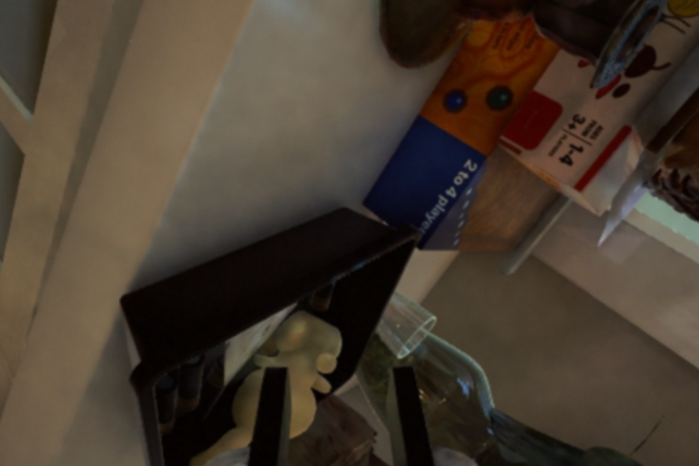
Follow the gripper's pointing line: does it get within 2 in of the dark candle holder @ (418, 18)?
Nope.
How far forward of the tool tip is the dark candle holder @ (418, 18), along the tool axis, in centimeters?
The dark candle holder @ (418, 18): 12.9 cm.
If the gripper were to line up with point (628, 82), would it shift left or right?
That's right.
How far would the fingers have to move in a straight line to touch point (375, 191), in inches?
My estimate: 6.7 in.
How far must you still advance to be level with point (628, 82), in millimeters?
Roughly 124 mm ahead of the tips.
